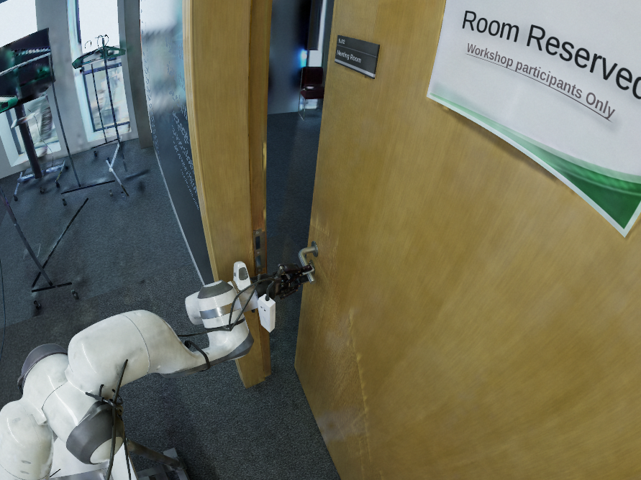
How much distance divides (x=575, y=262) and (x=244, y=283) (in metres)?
0.671

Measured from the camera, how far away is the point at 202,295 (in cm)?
60.2

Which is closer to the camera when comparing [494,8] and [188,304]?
[494,8]

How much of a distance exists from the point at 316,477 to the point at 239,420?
1.631 ft

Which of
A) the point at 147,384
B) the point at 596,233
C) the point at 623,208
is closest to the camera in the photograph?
the point at 623,208

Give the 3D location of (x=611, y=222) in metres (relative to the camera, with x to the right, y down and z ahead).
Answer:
(0.250, -0.012, 0.168)

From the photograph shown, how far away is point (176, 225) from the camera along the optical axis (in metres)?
2.372

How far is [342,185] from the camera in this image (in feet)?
2.143

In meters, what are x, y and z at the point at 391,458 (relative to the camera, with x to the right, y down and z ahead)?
(0.191, 0.578, 0.625)

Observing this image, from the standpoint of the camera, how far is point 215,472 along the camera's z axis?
1082mm

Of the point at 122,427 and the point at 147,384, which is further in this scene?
the point at 147,384

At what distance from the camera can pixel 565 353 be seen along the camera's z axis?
22.1 cm

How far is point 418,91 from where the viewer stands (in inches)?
14.44

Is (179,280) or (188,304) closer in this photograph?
(188,304)

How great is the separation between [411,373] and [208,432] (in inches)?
50.22

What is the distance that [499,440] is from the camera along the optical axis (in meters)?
0.303

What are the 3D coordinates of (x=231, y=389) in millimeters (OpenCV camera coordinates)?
(-480, 827, 1441)

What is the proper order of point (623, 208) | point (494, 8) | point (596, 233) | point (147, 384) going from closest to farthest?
point (623, 208), point (596, 233), point (494, 8), point (147, 384)

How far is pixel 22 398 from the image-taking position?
9.32 inches

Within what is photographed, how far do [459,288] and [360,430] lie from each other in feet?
2.258

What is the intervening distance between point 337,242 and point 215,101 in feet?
1.419

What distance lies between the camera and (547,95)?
0.199 m

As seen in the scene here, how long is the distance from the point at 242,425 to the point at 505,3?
5.708 feet
